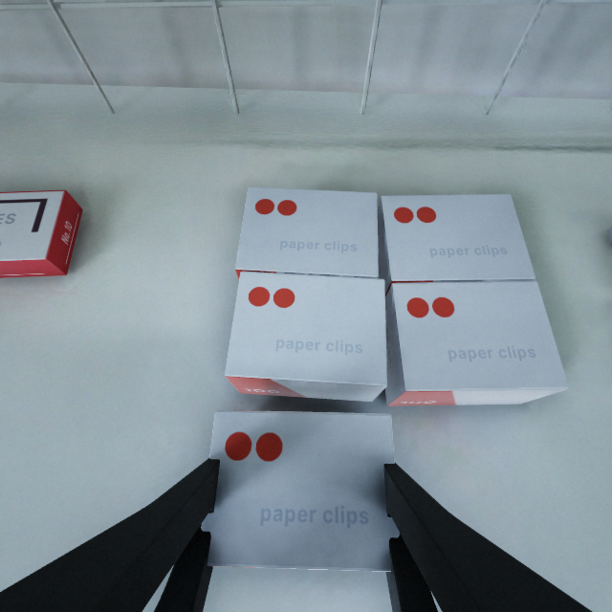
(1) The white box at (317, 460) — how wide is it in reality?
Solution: Approximately 4.4 centimetres.
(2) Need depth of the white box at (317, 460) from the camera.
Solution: It's about 10.0 centimetres away.
